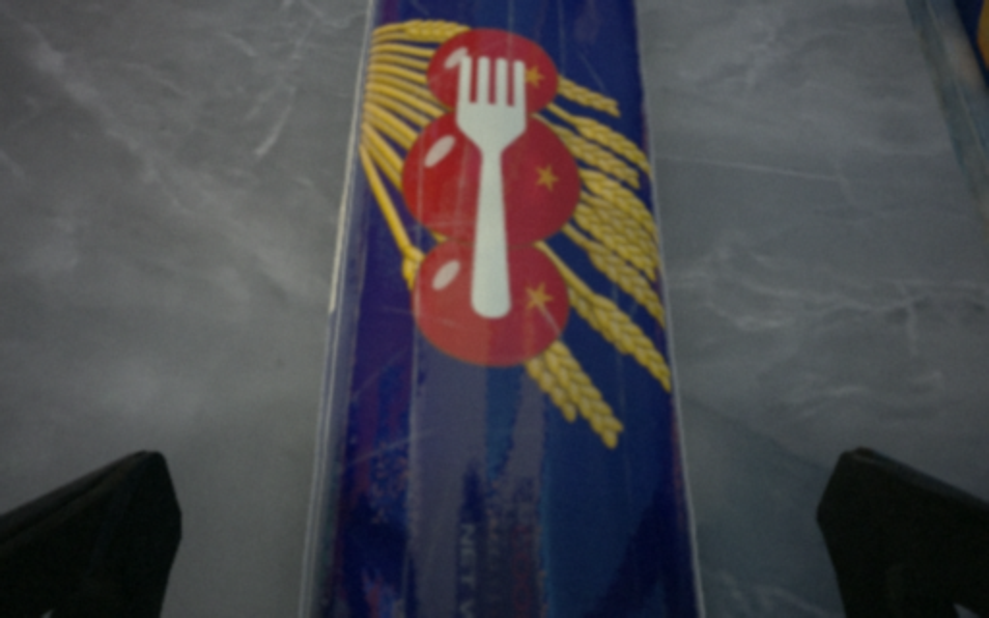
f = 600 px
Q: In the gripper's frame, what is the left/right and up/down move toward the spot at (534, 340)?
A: right: 5 mm / up: 10 mm
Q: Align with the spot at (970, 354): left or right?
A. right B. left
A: A
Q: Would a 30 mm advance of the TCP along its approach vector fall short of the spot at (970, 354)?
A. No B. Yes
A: B
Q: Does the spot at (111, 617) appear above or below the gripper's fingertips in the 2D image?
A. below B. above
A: A
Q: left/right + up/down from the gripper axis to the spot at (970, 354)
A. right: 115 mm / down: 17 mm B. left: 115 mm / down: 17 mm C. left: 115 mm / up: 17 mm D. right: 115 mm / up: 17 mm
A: A
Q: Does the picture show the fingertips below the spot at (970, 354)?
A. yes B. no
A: A
